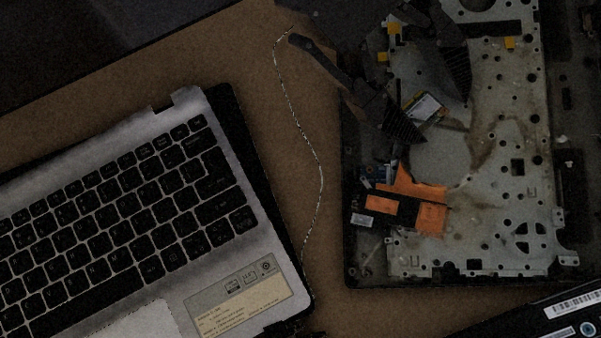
How far from the camera would you say pixel (x=217, y=189) is?
21.4 inches or so.
Along the viewing direction, how far away is the heatsink plate at (x=405, y=192)?
The heatsink plate at (x=405, y=192) sits about 20.8 inches away.
What's the camera depth reading for the small blue circuit board at (x=372, y=177)?
Around 21.2 inches.
Estimate how far from the lens pixel (x=321, y=53) is.
Its depth is about 18.2 inches.
Does pixel (x=86, y=226) fall at a range of less than 50 inches from the camera?
yep
